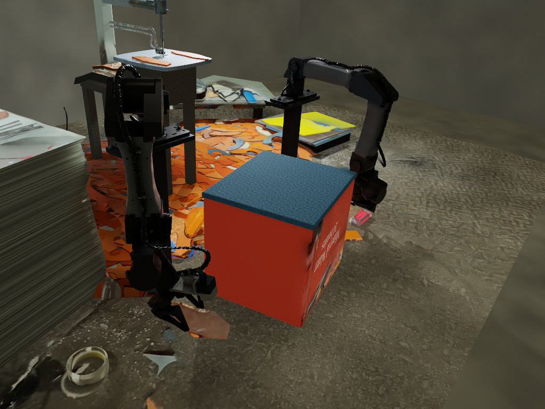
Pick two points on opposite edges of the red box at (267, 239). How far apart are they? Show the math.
Real size ~ 45.4 cm
Opposite edges: (251, 308), (288, 156)
Size in pixels = sqrt((288 - 251)**2 + (308 - 156)**2) = 156 px
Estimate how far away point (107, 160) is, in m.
1.791
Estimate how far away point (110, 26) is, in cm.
155.9
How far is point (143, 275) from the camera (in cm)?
81.3
